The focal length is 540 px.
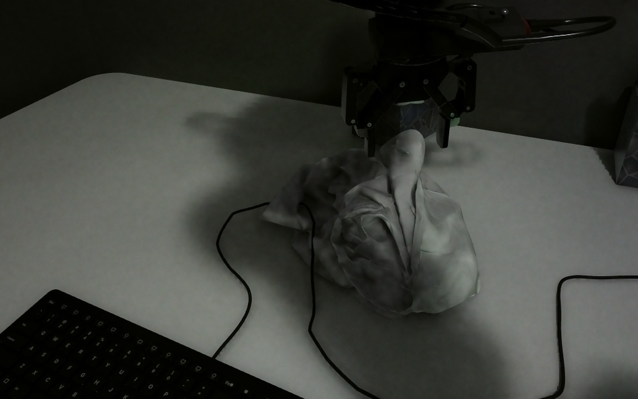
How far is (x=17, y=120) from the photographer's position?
41.94 inches

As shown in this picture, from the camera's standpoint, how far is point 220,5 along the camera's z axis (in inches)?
42.51

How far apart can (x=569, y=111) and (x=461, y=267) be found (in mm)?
446

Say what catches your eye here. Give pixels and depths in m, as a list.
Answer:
- grey white towel (418,263): 0.568 m
- black cable (314,302): 0.612 m

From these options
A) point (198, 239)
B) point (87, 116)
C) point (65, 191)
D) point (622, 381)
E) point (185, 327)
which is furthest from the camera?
point (87, 116)

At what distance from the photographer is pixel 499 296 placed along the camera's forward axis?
615mm

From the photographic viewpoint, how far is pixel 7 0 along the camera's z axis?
1089mm

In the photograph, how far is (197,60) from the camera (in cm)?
118.1

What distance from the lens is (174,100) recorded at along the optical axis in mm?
1114

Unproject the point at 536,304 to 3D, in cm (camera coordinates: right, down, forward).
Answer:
(24.3, 11.7, 60.2)

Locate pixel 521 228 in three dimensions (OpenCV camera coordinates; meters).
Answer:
(0.269, 0.038, 0.715)

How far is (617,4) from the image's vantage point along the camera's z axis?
30.66 inches

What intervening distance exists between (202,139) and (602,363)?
0.705 m

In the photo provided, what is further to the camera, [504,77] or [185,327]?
[504,77]

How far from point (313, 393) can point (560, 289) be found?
30.8cm

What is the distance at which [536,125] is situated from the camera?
3.033ft

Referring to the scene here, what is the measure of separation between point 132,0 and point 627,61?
969 millimetres

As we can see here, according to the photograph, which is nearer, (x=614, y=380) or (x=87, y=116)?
(x=614, y=380)
